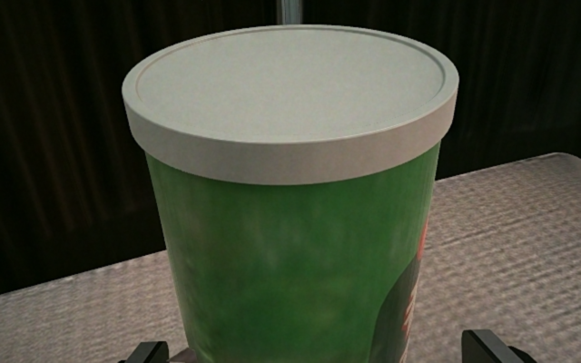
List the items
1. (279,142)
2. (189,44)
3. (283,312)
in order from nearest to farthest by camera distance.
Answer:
(279,142)
(283,312)
(189,44)

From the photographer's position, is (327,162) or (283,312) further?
(283,312)

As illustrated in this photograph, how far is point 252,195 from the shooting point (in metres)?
0.081

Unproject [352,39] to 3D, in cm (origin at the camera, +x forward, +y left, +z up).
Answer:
(12.0, -1.6, 3.6)

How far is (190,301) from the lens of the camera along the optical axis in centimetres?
10.8

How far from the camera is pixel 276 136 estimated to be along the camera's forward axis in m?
0.074

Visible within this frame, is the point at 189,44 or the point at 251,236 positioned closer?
the point at 251,236

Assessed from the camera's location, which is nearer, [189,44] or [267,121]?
[267,121]

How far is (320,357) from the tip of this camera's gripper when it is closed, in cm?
4.5

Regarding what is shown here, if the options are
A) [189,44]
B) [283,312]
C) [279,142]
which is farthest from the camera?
[189,44]

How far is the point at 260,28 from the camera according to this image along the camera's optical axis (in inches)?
5.05

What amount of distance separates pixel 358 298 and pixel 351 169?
1.28 inches

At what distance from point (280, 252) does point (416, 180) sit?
0.095 feet

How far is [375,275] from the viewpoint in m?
0.096

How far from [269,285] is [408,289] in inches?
1.41

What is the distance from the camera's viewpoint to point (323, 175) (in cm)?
7.6

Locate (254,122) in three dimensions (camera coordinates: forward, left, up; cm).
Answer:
(8.1, 0.6, 1.0)

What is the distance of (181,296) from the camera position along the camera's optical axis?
113 mm

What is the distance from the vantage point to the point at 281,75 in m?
0.099

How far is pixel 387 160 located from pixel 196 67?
50 millimetres

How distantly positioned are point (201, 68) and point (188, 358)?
71mm

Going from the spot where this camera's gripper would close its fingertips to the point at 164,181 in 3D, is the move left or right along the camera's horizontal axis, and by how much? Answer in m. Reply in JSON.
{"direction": "left", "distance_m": 0.031}

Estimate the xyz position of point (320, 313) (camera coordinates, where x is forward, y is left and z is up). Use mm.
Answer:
(96, -6, -27)

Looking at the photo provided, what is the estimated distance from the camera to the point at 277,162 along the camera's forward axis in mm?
75

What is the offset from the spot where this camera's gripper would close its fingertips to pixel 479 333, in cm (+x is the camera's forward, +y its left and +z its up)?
(-1.4, -4.5, 1.2)
